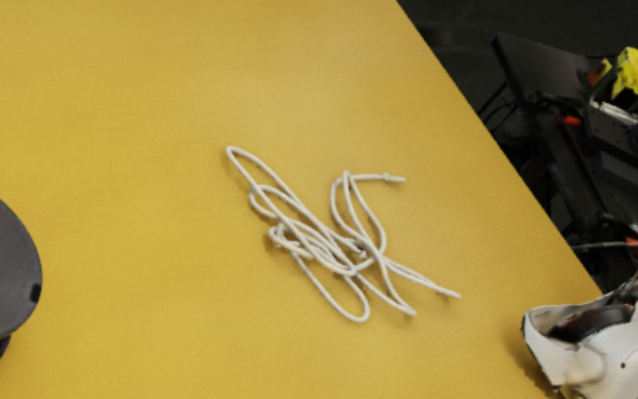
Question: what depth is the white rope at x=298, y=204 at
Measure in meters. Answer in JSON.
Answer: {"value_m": 1.74}

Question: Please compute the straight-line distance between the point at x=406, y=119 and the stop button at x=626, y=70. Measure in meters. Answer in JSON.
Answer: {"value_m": 0.44}

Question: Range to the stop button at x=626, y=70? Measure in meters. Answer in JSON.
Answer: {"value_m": 2.27}

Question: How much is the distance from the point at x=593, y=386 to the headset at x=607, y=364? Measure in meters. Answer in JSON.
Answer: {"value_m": 0.03}

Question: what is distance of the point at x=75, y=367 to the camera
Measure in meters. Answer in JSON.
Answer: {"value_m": 1.40}

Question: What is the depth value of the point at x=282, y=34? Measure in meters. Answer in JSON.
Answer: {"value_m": 1.97}

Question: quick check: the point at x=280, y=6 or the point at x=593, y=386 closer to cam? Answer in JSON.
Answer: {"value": "point at x=593, y=386"}

